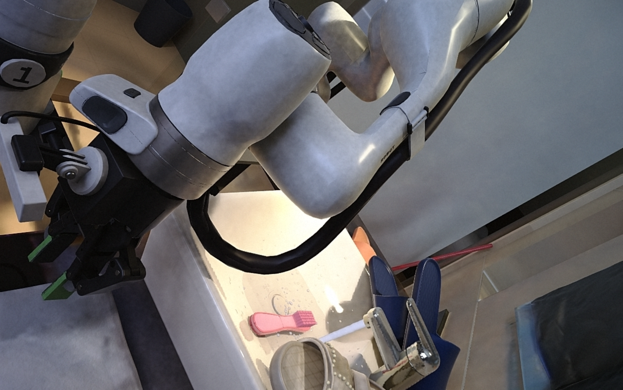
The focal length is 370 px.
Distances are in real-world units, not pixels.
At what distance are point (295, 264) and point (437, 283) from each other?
1.228 feet

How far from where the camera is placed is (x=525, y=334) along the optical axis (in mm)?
671

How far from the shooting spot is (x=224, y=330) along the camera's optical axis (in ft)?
1.372

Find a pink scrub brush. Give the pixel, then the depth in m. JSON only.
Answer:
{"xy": [302, 322], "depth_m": 0.622}

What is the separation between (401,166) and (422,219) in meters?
0.321

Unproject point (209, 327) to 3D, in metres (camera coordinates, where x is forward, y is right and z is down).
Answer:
(0.434, -0.121, 0.157)

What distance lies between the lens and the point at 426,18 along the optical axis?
40.6 cm

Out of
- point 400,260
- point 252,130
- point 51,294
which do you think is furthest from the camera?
point 400,260

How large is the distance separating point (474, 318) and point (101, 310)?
943 mm

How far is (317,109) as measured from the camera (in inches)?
14.17

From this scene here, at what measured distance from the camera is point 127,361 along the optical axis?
42.2 cm

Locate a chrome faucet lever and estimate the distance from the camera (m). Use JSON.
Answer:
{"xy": [419, 351], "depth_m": 0.532}

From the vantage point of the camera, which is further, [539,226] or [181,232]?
[539,226]

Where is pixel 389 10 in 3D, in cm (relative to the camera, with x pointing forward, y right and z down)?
(43.9, 9.3, -22.0)

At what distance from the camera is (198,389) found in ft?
1.577

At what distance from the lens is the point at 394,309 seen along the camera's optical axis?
2.248ft

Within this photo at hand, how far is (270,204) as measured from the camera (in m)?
0.676

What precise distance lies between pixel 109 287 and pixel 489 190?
6.336 ft
